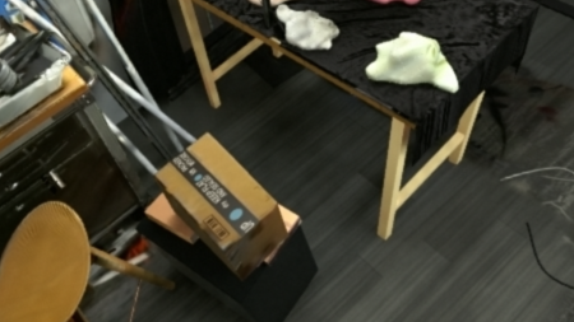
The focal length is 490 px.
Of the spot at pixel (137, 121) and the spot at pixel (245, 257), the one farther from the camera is the spot at pixel (137, 121).
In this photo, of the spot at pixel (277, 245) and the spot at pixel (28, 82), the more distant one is the spot at pixel (277, 245).
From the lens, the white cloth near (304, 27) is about 5 ft away.
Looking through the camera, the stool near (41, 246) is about 5 ft away.
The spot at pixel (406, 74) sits 5 ft from the camera.
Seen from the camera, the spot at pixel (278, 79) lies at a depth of 9 ft.
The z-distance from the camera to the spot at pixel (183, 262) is 5 ft.
